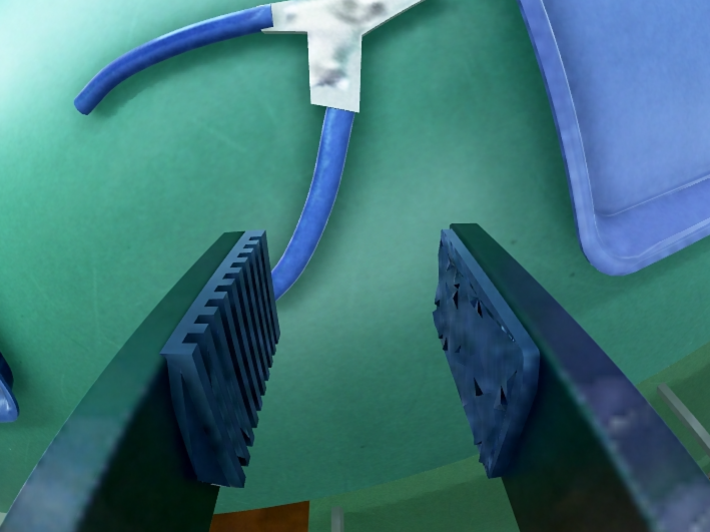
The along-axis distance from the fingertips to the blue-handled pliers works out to 5.5 centimetres.
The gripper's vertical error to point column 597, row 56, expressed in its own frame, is 6.1 centimetres up.
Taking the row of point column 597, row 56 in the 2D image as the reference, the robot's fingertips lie below it.
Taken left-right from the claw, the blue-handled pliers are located 0.7 centimetres left.
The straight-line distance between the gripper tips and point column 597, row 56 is 12.5 centimetres.
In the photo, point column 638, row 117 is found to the right of the gripper.
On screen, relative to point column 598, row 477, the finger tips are higher.
